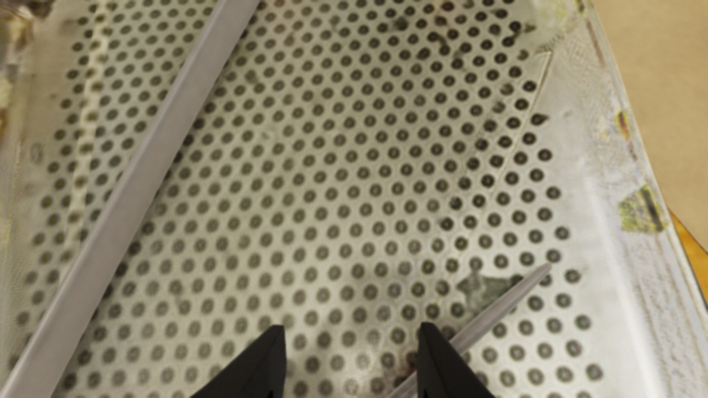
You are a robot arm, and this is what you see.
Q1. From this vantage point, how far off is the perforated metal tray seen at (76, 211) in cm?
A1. about 21.9cm

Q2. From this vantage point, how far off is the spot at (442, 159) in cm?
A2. about 21.2cm

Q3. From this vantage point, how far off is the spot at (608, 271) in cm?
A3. about 18.4cm

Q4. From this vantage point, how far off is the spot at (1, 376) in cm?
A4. about 19.3cm

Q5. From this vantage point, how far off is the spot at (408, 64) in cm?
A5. about 23.2cm

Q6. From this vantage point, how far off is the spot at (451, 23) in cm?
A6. about 23.8cm

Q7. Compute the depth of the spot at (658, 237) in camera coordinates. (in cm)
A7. about 17.4cm

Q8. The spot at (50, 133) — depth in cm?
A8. about 23.5cm

